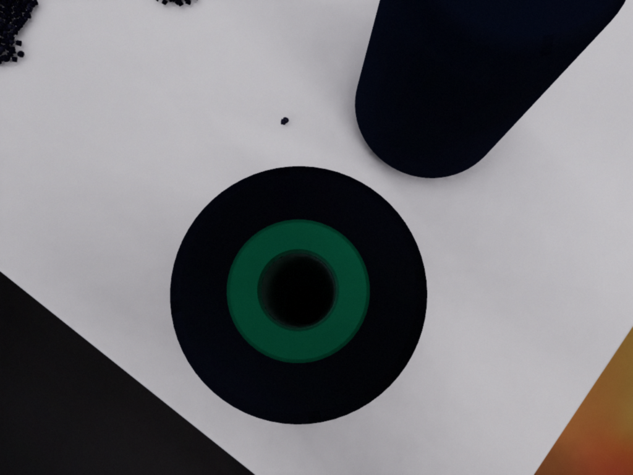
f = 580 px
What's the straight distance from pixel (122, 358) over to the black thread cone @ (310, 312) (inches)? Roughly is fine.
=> 3
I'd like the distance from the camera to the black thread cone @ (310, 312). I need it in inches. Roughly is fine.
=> 9
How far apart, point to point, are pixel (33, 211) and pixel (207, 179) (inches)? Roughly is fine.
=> 3
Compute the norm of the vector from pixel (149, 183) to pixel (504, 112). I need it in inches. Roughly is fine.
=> 6
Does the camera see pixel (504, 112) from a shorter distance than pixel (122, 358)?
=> Yes.
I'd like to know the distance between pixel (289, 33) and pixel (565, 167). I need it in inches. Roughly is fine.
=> 5
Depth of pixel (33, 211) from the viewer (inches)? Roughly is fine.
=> 9
